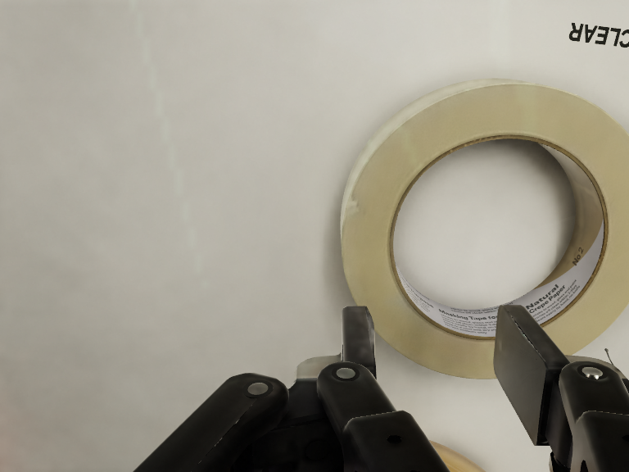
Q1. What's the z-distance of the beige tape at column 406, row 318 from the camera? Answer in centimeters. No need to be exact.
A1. 23

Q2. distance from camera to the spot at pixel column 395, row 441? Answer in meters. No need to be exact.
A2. 0.10

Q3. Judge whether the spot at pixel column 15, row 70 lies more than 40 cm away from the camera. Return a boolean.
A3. false

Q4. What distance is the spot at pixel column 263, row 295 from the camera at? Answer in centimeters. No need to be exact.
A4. 25

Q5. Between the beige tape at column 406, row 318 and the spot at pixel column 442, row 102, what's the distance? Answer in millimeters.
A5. 83

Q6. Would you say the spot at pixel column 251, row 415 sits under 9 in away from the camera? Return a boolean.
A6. true

